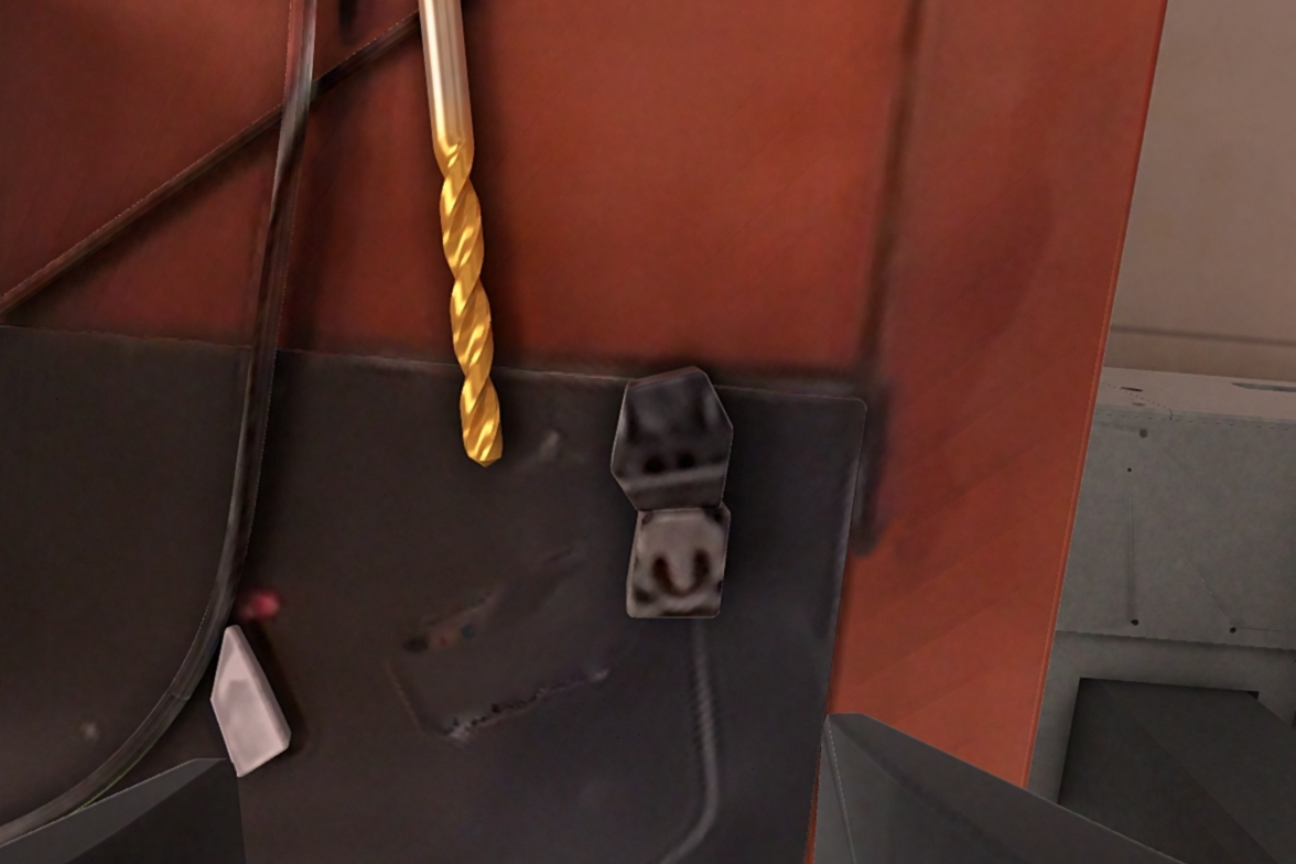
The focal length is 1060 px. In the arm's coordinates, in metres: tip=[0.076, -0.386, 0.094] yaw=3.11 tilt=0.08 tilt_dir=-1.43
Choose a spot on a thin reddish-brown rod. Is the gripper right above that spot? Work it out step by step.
Thin reddish-brown rod: pixel (218, 159)
Going straight down, the gripper lands at: (576, 429)
Offset right in the picture ≈ -0.062 m
Offset up in the picture ≈ 0.049 m
Picture right, in the arm's axes = (cos(yaw), sin(yaw)) = (cos(3.11), sin(3.11)) = (-1.000, 0.032)
Picture up, in the arm's axes = (-sin(yaw), cos(yaw)) = (-0.032, -1.000)
Move = offset right × picture right + offset up × picture up = -0.062 × (-1.000, 0.032) + 0.049 × (-0.032, -1.000) = (0.060, -0.051) m
New position = tip + move = (0.076, -0.386) + (0.060, -0.051) = (0.136, -0.437) m
Length of the move = √(0.060² + (-0.051)²) = 0.079 m
Lined up (within 0.02 m)? 0.079 ≥ 0.02, so no
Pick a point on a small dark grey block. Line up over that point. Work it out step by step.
Small dark grey block: pixel (688, 451)
Going straight down, the gripper lands at: (576, 429)
Offset right in the picture ≈ 0.020 m
Offset up in the picture ≈ -0.001 m
Picture right, in the arm's axes = (cos(yaw), sin(yaw)) = (cos(3.11), sin(3.11)) = (-1.000, 0.032)
Picture up, in the arm's axes = (-sin(yaw), cos(yaw)) = (-0.032, -1.000)
Move = offset right × picture right + offset up × picture up = 0.020 × (-1.000, 0.032) + (-0.001) × (-0.032, -1.000) = (-0.020, 0.002) m
New position = tip + move = (0.076, -0.386) + (-0.020, 0.002) = (0.056, -0.384) m
Length of the move = √((-0.020)² + 0.002²) = 0.02010 m
Lined up before the move (within 0.02 m)? 0.02010 ≥ 0.02, so no
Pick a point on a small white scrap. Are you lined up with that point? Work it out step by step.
Small white scrap: pixel (260, 716)
Going straight down, the gripper lands at: (576, 429)
Offset right in the picture ≈ -0.059 m
Offset up in the picture ≈ -0.055 m
Picture right, in the arm's axes = (cos(yaw), sin(yaw)) = (cos(3.11), sin(3.11)) = (-1.000, 0.032)
Picture up, in the arm's axes = (-sin(yaw), cos(yaw)) = (-0.032, -1.000)
Move = offset right × picture right + offset up × picture up = -0.059 × (-1.000, 0.032) + (-0.055) × (-0.032, -1.000) = (0.061, 0.053) m
New position = tip + move = (0.076, -0.386) + (0.061, 0.053) = (0.137, -0.333) m
Length of the move = √(0.061² + 0.053²) = 0.081 m
Lined up (within 0.02 m)? 0.081 ≥ 0.02, so no
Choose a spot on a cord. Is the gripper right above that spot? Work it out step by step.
Cord: pixel (282, 198)
Going straight down, the gripper lands at: (576, 429)
Offset right in the picture ≈ -0.049 m
Offset up in the picture ≈ 0.042 m
Picture right, in the arm's axes = (cos(yaw), sin(yaw)) = (cos(3.11), sin(3.11)) = (-1.000, 0.032)
Picture up, in the arm's axes = (-sin(yaw), cos(yaw)) = (-0.032, -1.000)
Move = offset right × picture right + offset up × picture up = -0.049 × (-1.000, 0.032) + 0.042 × (-0.032, -1.000) = (0.048, -0.044) m
New position = tip + move = (0.076, -0.386) + (0.048, -0.044) = (0.124, -0.430) m
Length of the move = √(0.048² + (-0.044)²) = 0.065 m
Lined up (within 0.02 m)? 0.065 ≥ 0.02, so no
